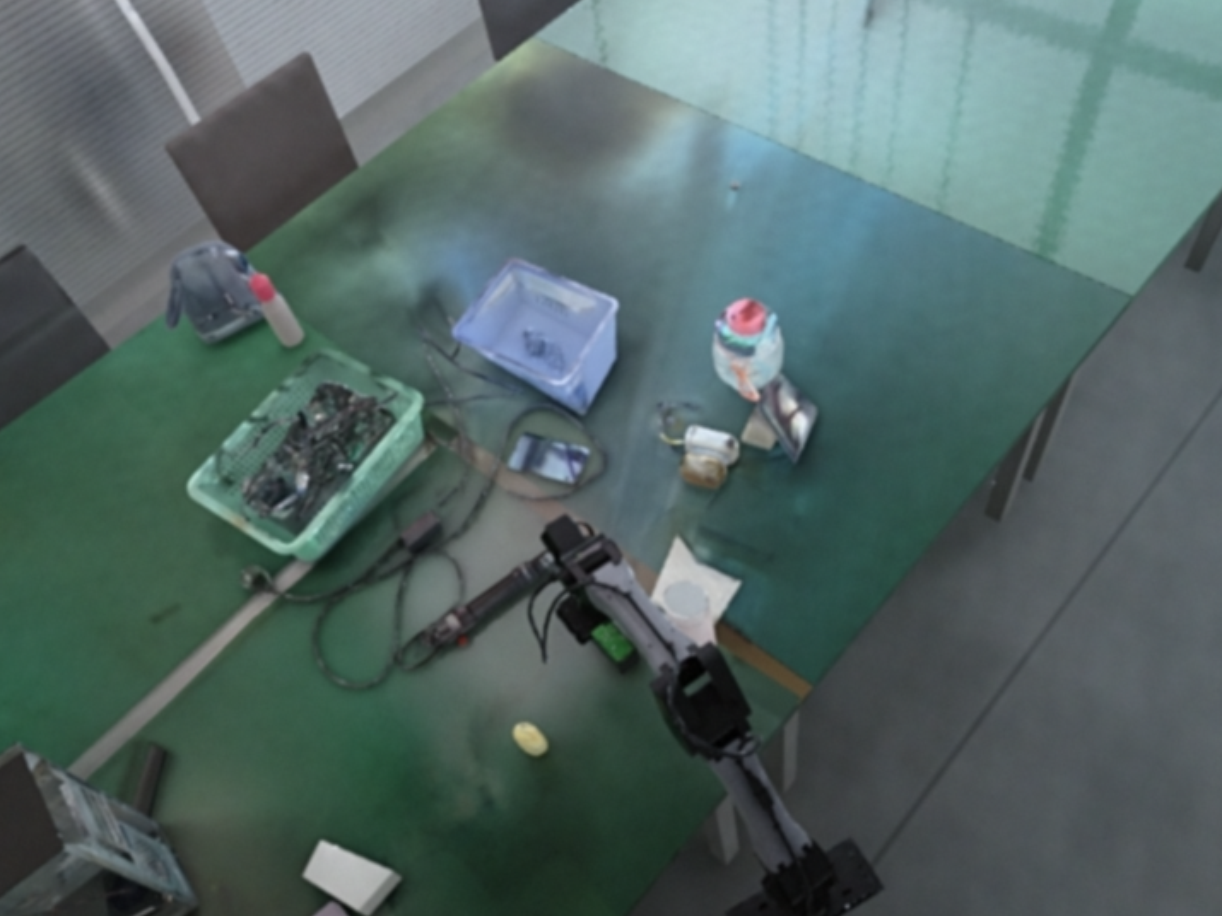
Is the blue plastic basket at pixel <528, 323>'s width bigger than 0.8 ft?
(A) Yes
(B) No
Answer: (A)
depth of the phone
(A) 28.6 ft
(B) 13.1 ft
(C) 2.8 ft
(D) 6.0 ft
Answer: (D)
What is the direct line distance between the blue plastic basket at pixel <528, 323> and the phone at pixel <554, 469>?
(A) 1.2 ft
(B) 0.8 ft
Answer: (A)
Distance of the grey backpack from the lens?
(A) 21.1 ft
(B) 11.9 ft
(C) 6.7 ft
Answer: (C)
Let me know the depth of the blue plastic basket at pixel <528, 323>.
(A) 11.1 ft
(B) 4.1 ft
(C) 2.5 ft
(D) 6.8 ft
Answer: (D)
